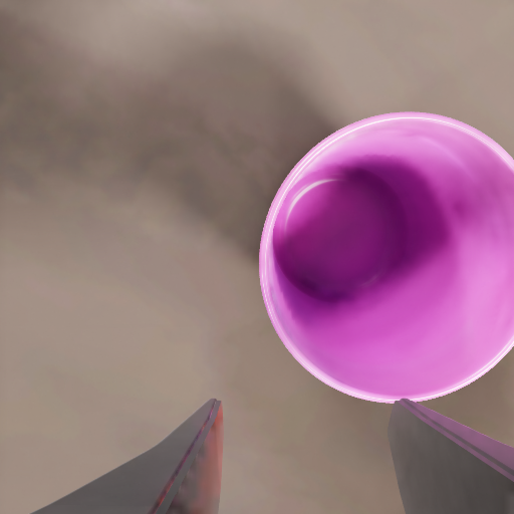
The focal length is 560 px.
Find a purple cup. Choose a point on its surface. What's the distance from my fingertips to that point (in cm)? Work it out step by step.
Where the fingertips would meet: at (306, 413), depth ~ 12.0 cm
Purple cup: at (377, 308), depth ~ 20.9 cm
Ahead = object depth - fingertip depth = 20.9 - 12.0 = 8.9 cm
Right of the fingertips ~ 3.4 cm
Down from the fingertips ~ -1.4 cm
Total distance = sqrt(ahead**2 + right**2 + down**2) = sqrt(8.9**2 + 3.4**2 + (-1.4)**2) = 9.6 cm
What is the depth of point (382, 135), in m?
0.157
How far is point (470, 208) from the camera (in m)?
0.173
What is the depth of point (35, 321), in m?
0.221
